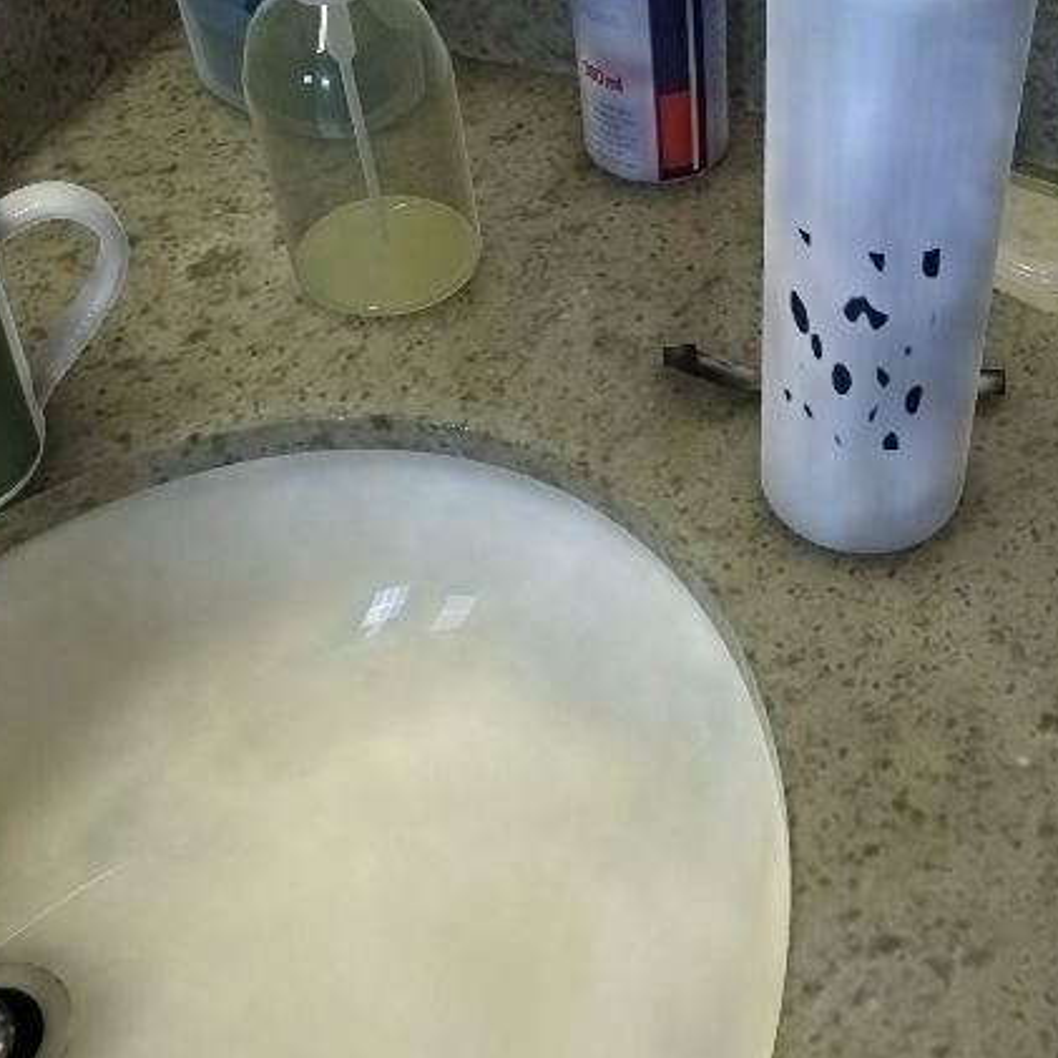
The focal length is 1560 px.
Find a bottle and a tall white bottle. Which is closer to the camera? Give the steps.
Bottle: pixel (652, 41), depth ~ 63.4 cm
Tall white bottle: pixel (860, 152), depth ~ 41.6 cm
Comparison: 41.6 < 63.4
Closer to the camera: tall white bottle
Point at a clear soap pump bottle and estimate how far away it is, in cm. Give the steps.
Pixel: (385, 119)
Edge pixels: (246, 98), (447, 48)
Size in the image = sqrt((447 - 246)**2 + (98 - 48)**2) = 207 px
Physical size ~ 7.5 cm
Distance = focal length * physical size / size in the image = 1560 * 7.5 / 207 = 56.5 cm
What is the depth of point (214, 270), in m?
0.643
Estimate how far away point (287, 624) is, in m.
0.628
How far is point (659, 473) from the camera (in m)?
0.564
